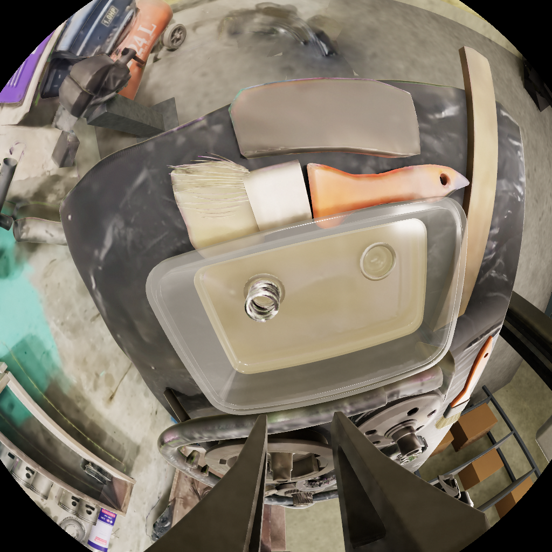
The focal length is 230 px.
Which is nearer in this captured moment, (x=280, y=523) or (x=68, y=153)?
(x=68, y=153)

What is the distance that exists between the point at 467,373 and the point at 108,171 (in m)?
0.41

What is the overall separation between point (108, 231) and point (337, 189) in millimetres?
149

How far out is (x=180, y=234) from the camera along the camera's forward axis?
129 mm

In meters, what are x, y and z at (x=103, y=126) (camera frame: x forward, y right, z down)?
(0.429, -0.504, -0.438)

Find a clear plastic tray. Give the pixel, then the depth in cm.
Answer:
(361, 290), 13.5 cm

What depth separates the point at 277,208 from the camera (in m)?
0.11

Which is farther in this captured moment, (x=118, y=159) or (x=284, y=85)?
(x=118, y=159)

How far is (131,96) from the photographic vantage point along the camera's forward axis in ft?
1.72

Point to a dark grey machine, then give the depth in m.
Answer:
[119, 77], 0.307 m

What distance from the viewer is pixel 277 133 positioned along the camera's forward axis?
0.304 feet

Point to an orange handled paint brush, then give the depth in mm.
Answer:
[486, 349], 167 mm

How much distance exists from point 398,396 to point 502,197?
0.18 meters

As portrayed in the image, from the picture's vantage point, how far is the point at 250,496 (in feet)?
0.12

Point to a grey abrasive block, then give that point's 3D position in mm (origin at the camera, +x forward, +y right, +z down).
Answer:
(351, 103), at (85, 37, -85)

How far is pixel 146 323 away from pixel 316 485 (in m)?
0.40

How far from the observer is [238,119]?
0.09m

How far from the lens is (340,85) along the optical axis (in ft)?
0.27

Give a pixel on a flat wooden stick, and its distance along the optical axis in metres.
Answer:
(483,164), 0.099 metres

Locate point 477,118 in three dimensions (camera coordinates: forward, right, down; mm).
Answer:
(86, 140, -109)

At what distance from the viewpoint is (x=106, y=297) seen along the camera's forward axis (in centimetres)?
14.7
